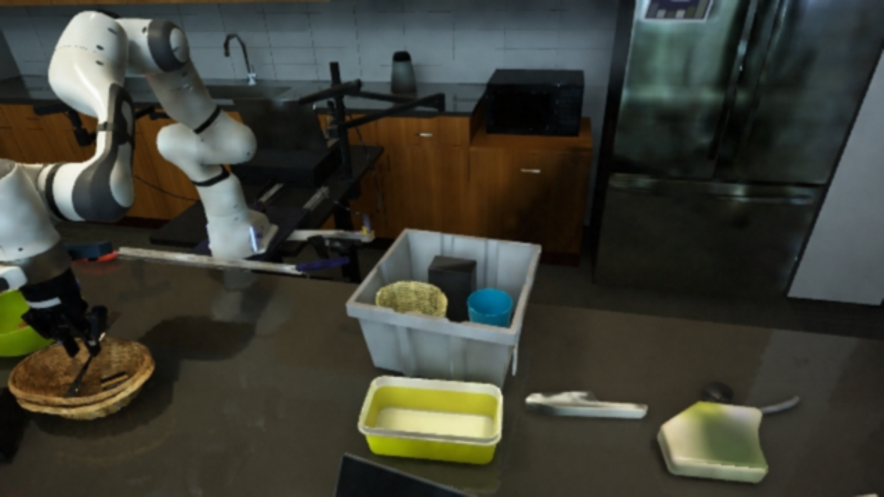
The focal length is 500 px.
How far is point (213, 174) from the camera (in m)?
1.38
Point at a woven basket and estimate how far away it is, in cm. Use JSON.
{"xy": [78, 414], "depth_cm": 86.0}
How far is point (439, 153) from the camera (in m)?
2.66
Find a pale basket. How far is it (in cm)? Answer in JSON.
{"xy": [410, 294], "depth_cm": 100.6}
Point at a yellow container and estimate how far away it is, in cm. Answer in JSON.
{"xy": [426, 416], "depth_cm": 87.1}
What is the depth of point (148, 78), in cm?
115.3
